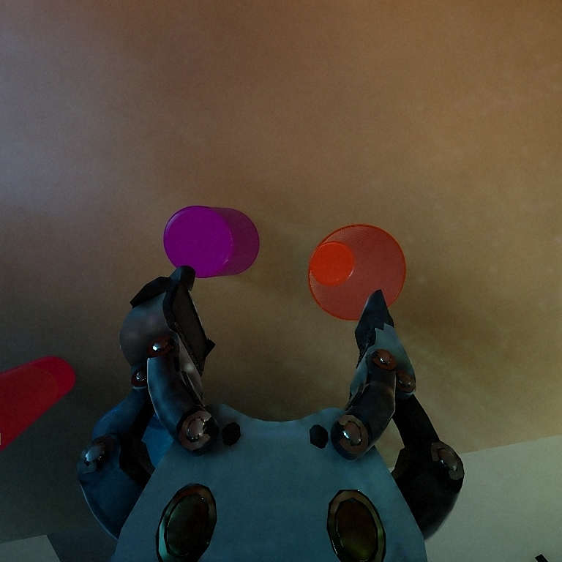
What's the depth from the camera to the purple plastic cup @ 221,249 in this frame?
15.7 centimetres

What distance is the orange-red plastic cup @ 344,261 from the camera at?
23.9 centimetres

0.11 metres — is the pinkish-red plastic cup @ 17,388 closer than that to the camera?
no

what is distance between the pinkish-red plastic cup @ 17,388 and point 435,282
47.6 centimetres

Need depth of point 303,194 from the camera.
22.8 centimetres

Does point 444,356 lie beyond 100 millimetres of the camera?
yes

